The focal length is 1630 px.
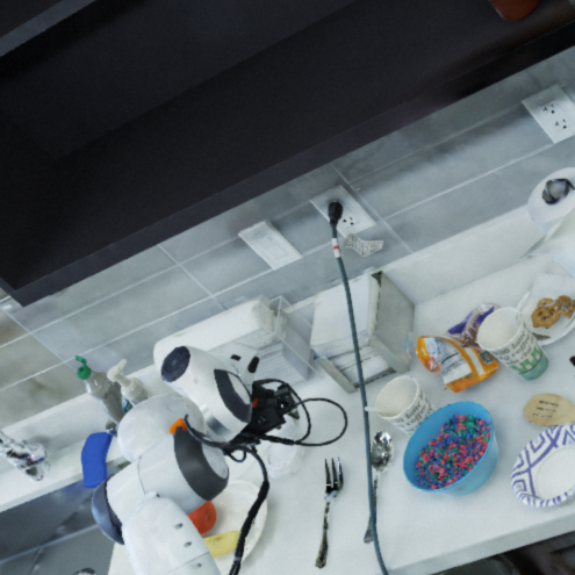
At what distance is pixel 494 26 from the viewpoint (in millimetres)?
2282

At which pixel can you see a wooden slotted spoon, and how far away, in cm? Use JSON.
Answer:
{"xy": [574, 412], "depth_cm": 264.0}

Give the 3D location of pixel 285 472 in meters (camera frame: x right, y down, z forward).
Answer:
(-0.004, 0.341, 3.007)

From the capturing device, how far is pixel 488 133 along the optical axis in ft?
9.107

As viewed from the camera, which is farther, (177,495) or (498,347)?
(498,347)

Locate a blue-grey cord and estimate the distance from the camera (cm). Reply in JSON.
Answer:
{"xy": [367, 453], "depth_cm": 276.2}

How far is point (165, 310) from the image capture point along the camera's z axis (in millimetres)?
3202

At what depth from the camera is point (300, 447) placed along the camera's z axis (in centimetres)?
301.5

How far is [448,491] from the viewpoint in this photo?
104.42 inches

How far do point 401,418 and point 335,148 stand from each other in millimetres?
573

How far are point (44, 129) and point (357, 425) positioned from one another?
2.548 ft

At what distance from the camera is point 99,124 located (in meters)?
2.836

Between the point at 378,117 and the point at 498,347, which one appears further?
the point at 498,347

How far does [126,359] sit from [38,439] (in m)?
0.344

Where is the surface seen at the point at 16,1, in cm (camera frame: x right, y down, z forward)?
(-39.2, -41.4, 234.7)

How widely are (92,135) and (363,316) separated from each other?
0.583m

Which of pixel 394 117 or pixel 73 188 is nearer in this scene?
pixel 394 117

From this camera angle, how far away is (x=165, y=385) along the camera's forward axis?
3.343 meters

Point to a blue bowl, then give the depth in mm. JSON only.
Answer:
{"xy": [411, 450], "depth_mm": 2752}

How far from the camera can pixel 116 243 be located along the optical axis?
2.585m

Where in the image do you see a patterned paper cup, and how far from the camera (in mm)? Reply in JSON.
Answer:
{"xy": [505, 347], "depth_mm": 2687}
